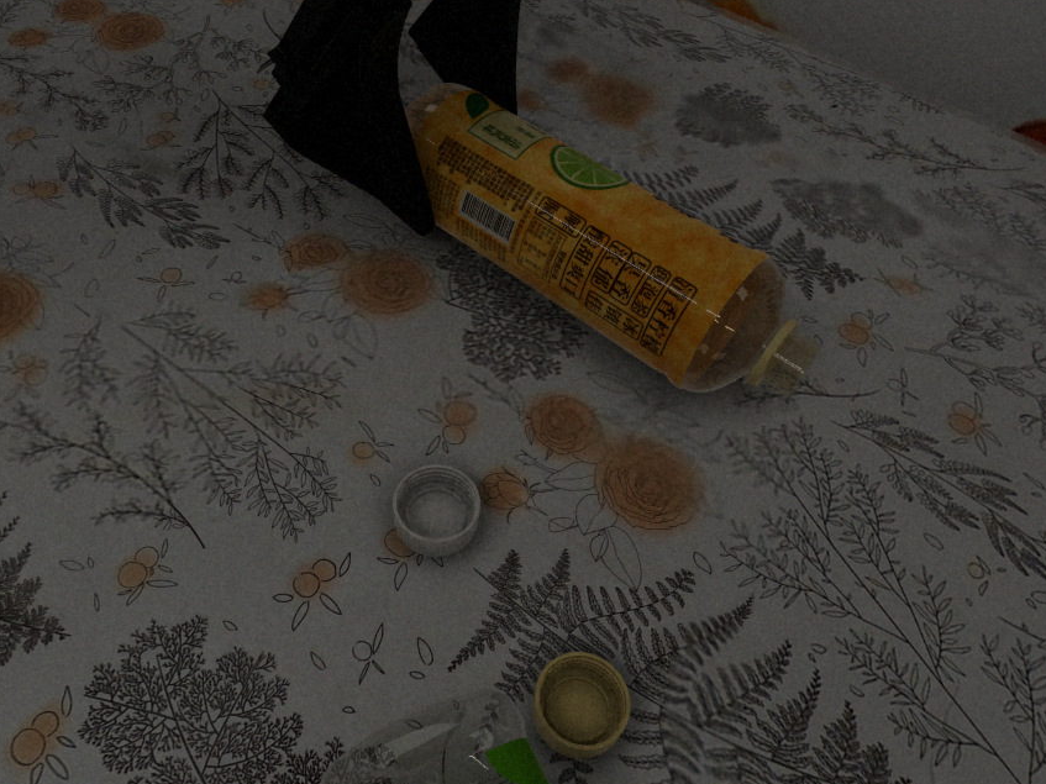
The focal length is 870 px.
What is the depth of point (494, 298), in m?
0.399
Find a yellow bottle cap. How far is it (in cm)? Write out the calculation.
Location: (572, 696)
Edges: (557, 751), (603, 659)
Size in the image = √((603 − 557)² + (751 − 659)²) = 103 px
Physical size ≈ 3.2 cm
Depth = focal length × physical size ÷ size in the image = 870 × 3.2 ÷ 103 = 27.0 cm
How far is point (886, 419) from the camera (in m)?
0.366
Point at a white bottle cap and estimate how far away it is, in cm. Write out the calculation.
Location: (452, 516)
Edges: (436, 464), (436, 556)
Size in the image = 556 − 464 = 92 px
Physical size ≈ 3.4 cm
Depth = focal length × physical size ÷ size in the image = 870 × 3.4 ÷ 92 = 32.2 cm
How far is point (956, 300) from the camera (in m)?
0.413
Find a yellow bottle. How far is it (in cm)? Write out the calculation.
Location: (635, 287)
Edges: (567, 311), (638, 184)
Size in the image = √((638 − 567)² + (311 − 184)²) = 145 px
Physical size ≈ 5.9 cm
Depth = focal length × physical size ÷ size in the image = 870 × 5.9 ÷ 145 = 35.4 cm
